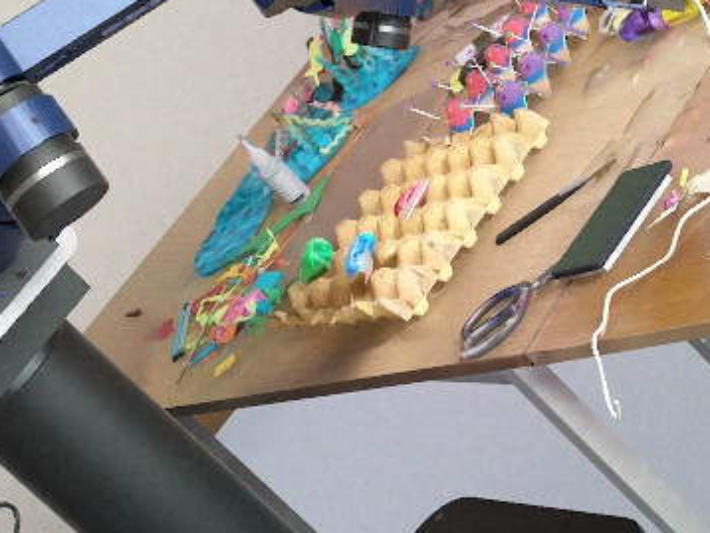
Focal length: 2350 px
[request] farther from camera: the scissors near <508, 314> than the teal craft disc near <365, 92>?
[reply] No
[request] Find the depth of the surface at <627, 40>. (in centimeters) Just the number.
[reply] 265
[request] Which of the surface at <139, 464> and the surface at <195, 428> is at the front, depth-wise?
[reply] surface at <139, 464>
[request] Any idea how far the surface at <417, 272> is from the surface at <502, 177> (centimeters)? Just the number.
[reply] 15
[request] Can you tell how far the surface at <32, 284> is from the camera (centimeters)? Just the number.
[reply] 221
